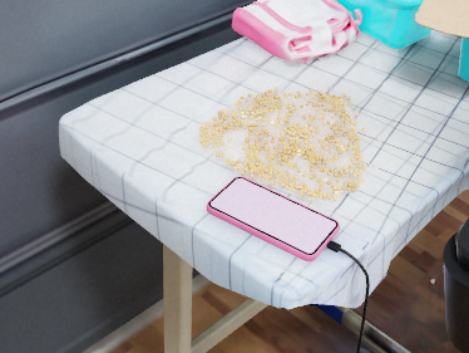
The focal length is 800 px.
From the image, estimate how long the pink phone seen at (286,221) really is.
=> 15.6 cm.
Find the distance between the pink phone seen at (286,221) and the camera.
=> 97.0 cm.
